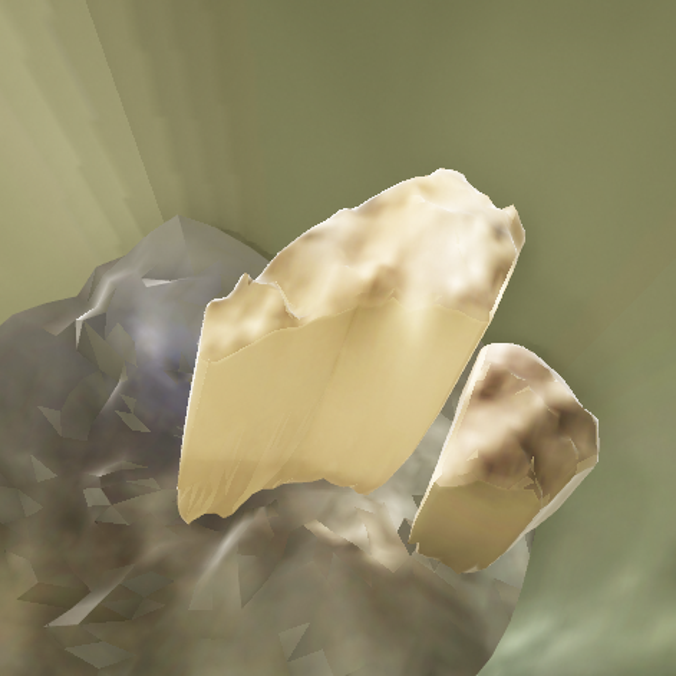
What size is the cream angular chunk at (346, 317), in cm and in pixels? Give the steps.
Physical span ≈ 12.0 cm
Edges: (242, 503), (426, 176)
Span in pixels = √((426 - 242)² + (503 - 176)²) = 375 px
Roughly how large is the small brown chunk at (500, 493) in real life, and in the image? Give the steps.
Physical span ≈ 6.2 cm
Edges: (466, 572), (554, 371)
Span in pixels = √((554 - 466)² + (572 - 371)²) = 219 px
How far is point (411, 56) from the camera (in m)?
0.172
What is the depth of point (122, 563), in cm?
17.2
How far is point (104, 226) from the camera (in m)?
0.228
